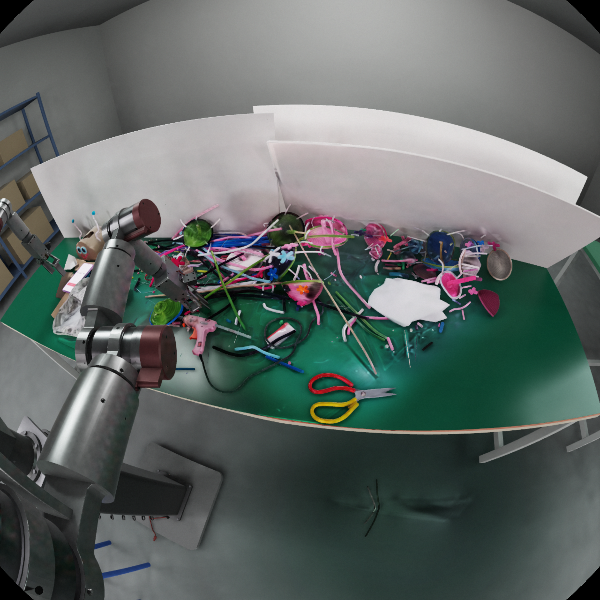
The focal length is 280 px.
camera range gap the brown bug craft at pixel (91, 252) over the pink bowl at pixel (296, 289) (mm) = 193
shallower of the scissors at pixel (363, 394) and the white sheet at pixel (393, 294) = scissors
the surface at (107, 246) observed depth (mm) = 374
